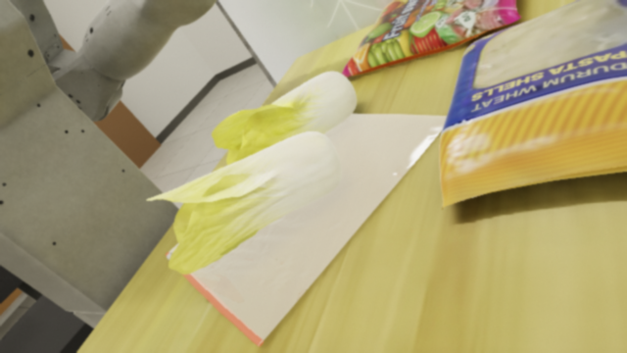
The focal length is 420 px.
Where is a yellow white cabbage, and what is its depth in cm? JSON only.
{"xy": [199, 231], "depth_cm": 37.6}
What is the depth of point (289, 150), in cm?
40.3
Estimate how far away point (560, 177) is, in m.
0.27
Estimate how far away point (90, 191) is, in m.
0.57
